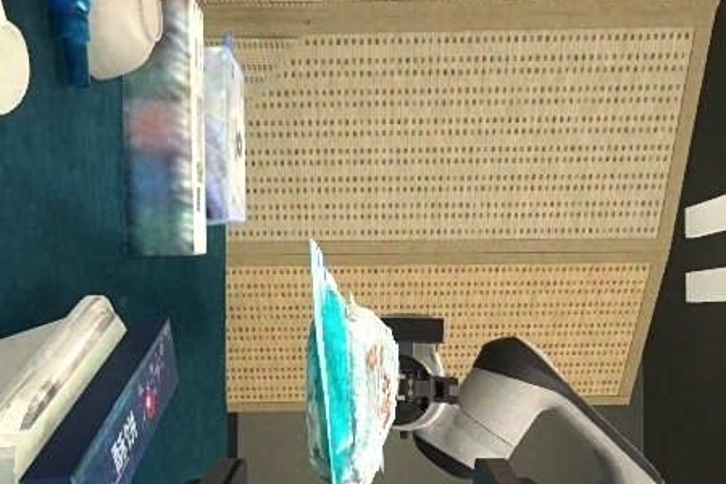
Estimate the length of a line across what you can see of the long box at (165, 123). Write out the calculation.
True size ≈ 8.5 cm
Endpoints: (123, 124), (204, 123)
Size in the image = √((204 − 123)² + (124 − 123)²) = 81 px
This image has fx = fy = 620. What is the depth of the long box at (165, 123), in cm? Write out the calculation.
Distance = focal length × true size ÷ size in the image = 620 × 8.5 ÷ 81 = 65.1 cm
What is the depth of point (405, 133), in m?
1.340
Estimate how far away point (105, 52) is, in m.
0.554
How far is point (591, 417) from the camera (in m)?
0.711
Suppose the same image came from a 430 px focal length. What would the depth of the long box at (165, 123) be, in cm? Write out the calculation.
Distance = focal length × true size ÷ size in the image = 430 × 8.5 ÷ 81 = 45.1 cm
